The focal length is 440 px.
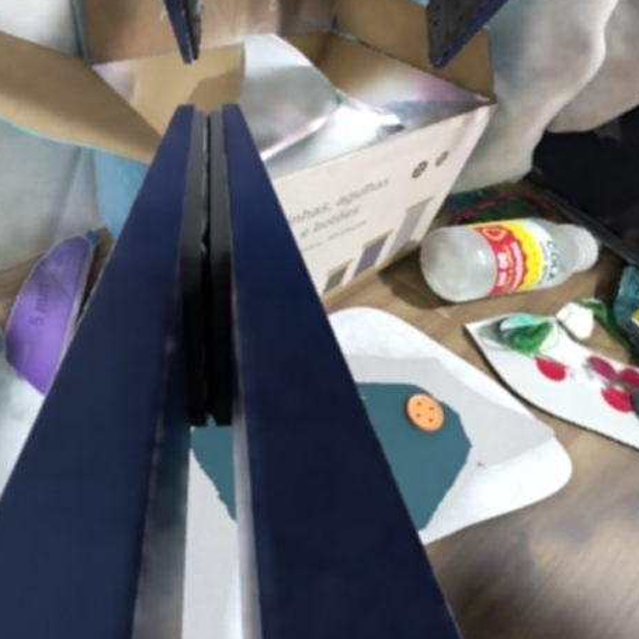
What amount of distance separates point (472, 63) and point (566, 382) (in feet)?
0.496

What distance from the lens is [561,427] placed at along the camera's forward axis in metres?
0.243

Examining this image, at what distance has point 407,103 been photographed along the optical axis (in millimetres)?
227

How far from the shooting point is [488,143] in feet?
0.837

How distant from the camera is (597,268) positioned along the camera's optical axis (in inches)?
11.52

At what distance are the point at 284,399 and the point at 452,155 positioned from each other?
0.685 ft

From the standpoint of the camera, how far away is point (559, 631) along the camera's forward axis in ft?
0.682

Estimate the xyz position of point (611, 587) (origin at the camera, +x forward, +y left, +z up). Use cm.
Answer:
(21.8, -9.2, -8.0)

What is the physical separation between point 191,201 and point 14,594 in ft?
0.120

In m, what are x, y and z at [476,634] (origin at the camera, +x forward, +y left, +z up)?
(0.201, -0.043, -0.093)

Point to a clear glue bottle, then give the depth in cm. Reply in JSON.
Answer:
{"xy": [475, 274], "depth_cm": 23.1}

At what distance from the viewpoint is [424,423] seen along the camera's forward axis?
0.697 feet

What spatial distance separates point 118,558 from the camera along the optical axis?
0.069ft

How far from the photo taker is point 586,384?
0.252 meters
